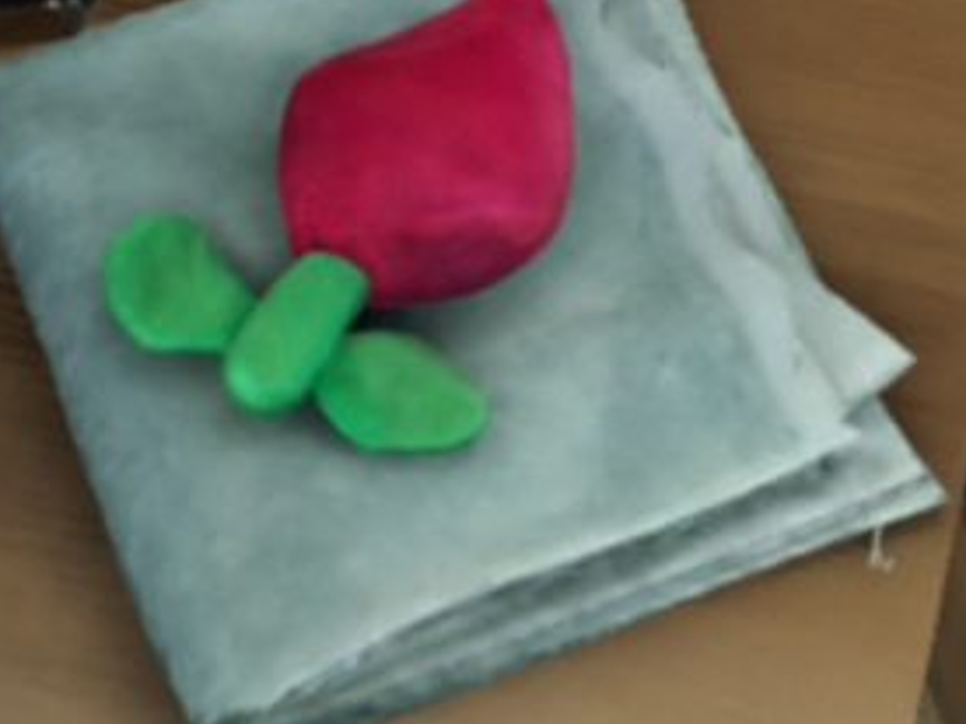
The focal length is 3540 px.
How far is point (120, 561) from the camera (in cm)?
73.5
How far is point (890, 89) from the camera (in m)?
0.815
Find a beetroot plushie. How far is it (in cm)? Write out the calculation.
Position in the image: (477, 155)
Edge pixels: (228, 396), (573, 95)
Size in pixels = √((573 − 228)² + (396 − 95)²) = 458 px
Physical size ≈ 9.7 cm
Distance = focal length × physical size ÷ size in pixels = 3540 × 9.7 ÷ 458 = 75.0 cm
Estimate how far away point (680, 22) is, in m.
0.820
